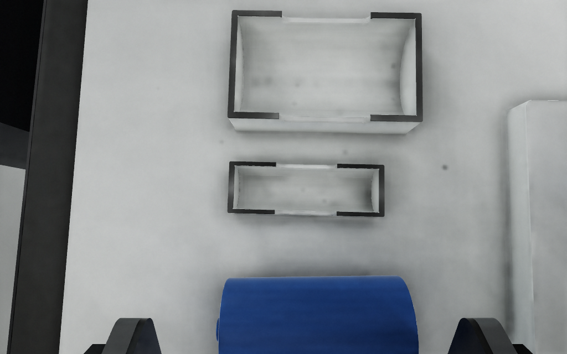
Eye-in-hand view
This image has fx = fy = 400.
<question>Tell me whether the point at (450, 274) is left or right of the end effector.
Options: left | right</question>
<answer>right</answer>
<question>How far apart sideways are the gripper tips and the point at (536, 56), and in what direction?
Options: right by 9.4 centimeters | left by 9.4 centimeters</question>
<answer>right by 9.4 centimeters</answer>
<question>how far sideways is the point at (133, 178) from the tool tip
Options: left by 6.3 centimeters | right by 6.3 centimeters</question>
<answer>left by 6.3 centimeters</answer>
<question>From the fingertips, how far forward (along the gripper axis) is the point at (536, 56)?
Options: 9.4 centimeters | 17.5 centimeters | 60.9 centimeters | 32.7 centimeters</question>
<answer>9.4 centimeters</answer>
